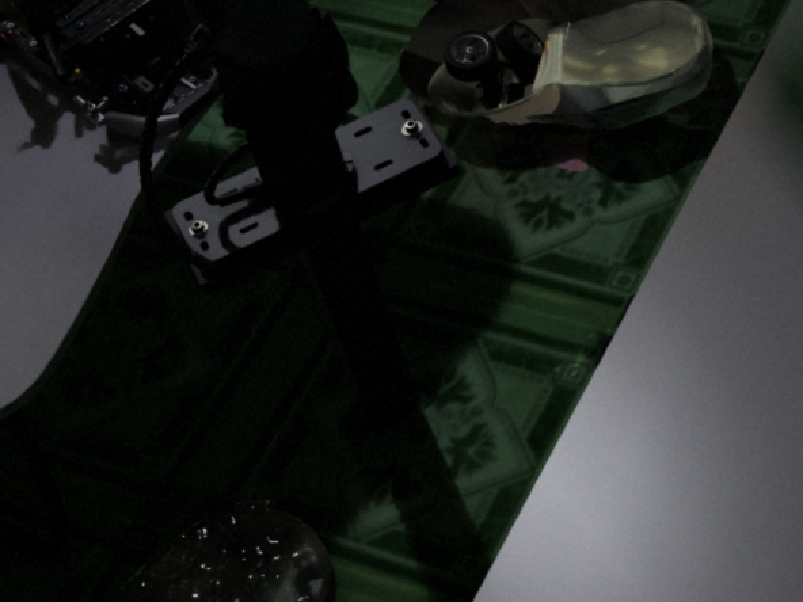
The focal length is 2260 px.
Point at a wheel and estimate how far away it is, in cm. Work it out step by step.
Position in the image: (472, 69)
Edge pixels: (443, 56), (497, 56)
Apparent span = 497 − 443 = 54 px
Real span ≈ 4.9 cm
Distance from the camera = focal length × real span / apparent span = 2260 × 4.9 / 54 = 205.1 cm
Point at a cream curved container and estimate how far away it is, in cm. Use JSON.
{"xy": [653, 57], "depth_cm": 206.0}
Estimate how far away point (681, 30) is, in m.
2.079
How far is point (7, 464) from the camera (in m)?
1.926
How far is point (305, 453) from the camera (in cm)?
187.9
